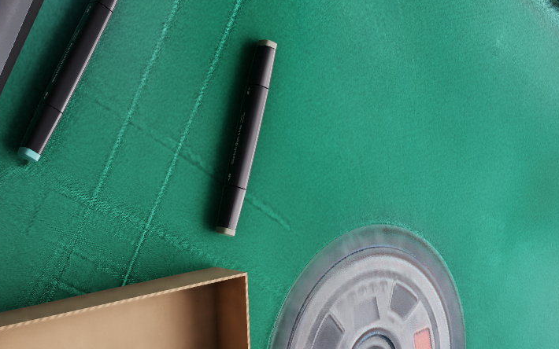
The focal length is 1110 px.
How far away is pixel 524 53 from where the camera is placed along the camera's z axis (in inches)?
42.41

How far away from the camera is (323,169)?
2.996 feet

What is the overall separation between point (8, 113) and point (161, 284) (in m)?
0.163

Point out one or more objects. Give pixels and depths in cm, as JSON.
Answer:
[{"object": "black marker", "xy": [34, 146], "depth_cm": 72.7}]

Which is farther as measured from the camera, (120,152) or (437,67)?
(437,67)

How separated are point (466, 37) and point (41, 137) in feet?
1.481

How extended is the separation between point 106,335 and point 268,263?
155 millimetres

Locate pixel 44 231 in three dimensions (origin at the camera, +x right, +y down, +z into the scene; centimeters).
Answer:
(-15.9, 3.9, 75.0)

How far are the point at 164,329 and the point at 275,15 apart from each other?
0.854 ft

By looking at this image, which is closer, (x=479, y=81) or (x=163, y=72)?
(x=163, y=72)

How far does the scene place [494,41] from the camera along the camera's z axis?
1.047 meters

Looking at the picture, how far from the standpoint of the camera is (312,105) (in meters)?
0.902

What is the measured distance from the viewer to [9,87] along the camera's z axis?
2.391 ft

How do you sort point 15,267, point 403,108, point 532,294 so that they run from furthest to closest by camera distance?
1. point 532,294
2. point 403,108
3. point 15,267

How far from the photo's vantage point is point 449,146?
1012 mm

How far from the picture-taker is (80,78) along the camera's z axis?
74.7cm

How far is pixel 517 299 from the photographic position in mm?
1086

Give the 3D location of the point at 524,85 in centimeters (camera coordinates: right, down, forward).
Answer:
(23.9, -8.7, 107.9)
